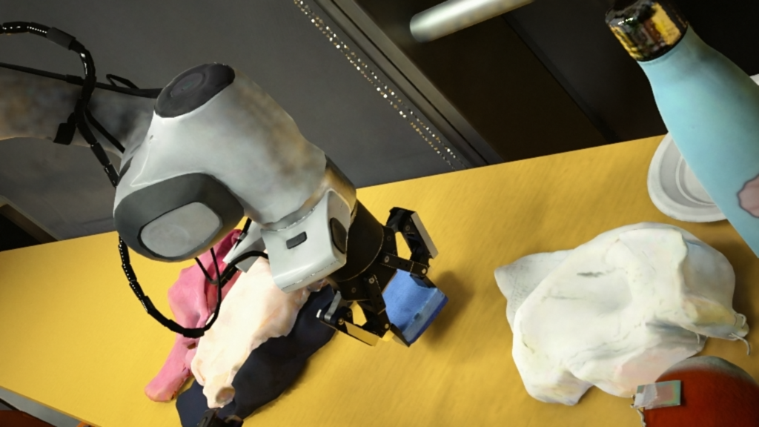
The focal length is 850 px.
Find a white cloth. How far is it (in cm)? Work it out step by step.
Position in the image: (642, 270)
Edge pixels: (512, 346), (735, 278)
Size in pixels = √((735 - 512)² + (346 - 278)²) = 233 px
Real size ≈ 18.0 cm
Distance = focal length × real size / size in pixels = 850 × 18.0 / 233 = 65.7 cm
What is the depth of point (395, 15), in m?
1.038
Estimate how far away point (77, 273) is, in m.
2.177
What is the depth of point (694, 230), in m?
0.732
